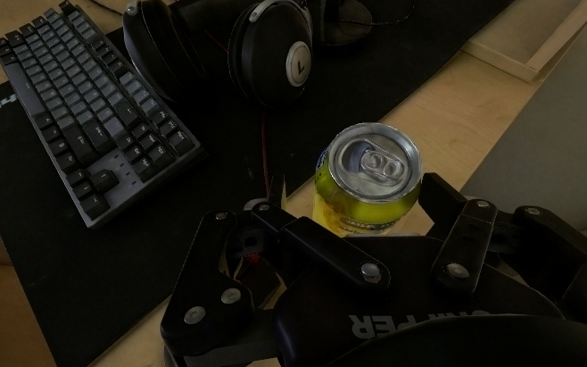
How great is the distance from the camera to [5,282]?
1.235ft

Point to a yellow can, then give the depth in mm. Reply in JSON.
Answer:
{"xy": [376, 187], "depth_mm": 137}

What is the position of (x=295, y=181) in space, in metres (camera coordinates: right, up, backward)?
(0.003, 0.001, -0.274)

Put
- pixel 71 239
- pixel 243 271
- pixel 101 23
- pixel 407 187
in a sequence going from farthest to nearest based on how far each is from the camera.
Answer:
1. pixel 101 23
2. pixel 71 239
3. pixel 243 271
4. pixel 407 187

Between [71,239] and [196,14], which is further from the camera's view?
[196,14]

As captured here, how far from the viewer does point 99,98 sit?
1.000 feet

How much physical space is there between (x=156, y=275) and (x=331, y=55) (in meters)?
0.344

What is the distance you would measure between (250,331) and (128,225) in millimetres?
247

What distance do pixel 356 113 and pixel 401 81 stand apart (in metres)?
0.086

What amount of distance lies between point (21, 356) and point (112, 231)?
0.740 feet

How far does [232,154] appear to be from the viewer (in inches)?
11.61

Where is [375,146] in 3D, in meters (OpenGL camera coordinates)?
(0.050, 0.022, -0.150)

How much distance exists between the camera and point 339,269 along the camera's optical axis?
0.243 ft

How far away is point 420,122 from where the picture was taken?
30.7 cm

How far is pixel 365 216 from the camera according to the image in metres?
0.138

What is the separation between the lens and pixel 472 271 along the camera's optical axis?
0.232 ft

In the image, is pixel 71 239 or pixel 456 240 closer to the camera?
pixel 456 240

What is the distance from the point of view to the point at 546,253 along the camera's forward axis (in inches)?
3.94

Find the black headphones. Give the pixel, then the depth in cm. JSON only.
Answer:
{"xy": [260, 11], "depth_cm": 24.6}
